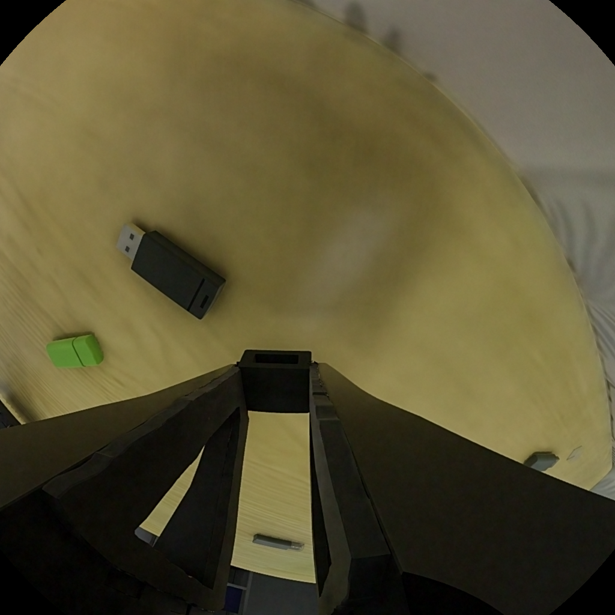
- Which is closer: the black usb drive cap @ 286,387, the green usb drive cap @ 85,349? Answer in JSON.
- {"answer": "black usb drive cap"}
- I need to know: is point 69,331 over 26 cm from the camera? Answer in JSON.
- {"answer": false}
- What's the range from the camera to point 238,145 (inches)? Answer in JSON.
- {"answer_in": 3.2}
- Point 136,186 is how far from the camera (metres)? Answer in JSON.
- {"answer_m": 0.088}
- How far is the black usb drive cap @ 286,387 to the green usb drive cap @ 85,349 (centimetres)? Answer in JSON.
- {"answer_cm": 12.7}
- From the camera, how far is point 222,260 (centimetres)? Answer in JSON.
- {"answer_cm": 9.9}
